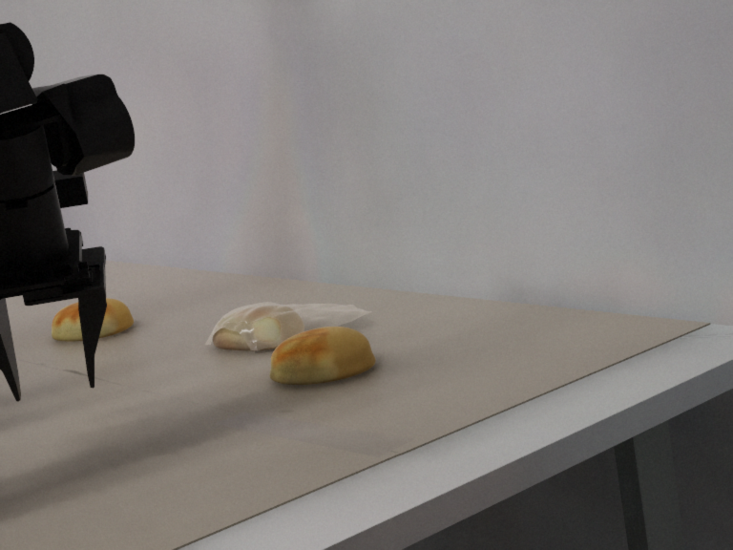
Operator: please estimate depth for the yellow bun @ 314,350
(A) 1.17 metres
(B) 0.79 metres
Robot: (A) 1.17 metres
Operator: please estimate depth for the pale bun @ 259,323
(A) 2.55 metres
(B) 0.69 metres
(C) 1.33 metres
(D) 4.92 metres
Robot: (C) 1.33 metres
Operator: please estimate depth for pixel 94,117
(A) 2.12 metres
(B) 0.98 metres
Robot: (B) 0.98 metres
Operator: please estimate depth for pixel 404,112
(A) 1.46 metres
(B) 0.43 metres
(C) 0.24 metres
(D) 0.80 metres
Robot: (A) 1.46 metres
